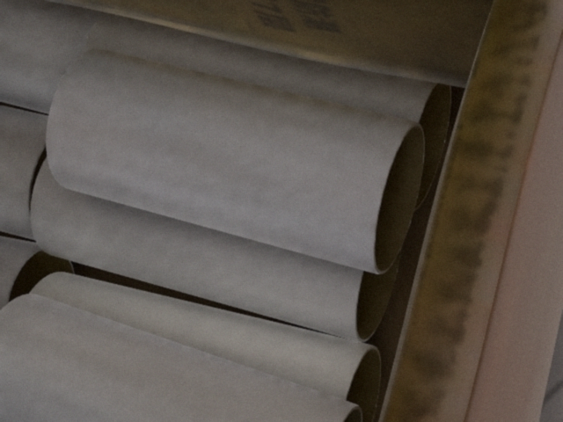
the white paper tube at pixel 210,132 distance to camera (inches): 12.9
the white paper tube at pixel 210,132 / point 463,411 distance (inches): 5.8
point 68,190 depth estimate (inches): 14.9
